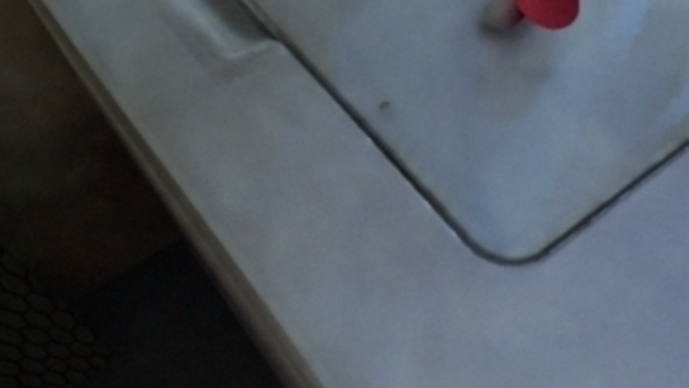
Need the closer of pixel <134, 382> and the red spoon at <546, 7> to the camera.
It looks like the red spoon at <546, 7> is nearer.
Tell me how far into the scene pixel <272, 105> sits, measured from the camera.
33.1 centimeters or so.
Would you say pixel <61, 41> lies more than 70 centimeters from where the camera is?
No.
Give me the range from the camera to pixel <316, 155>.
About 31.5 centimeters.
Give me the range from the camera to pixel <509, 142>.
Depth: 30.7 centimeters.
What depth does the camera see pixel <556, 118> at?
The depth is 31.1 centimeters.
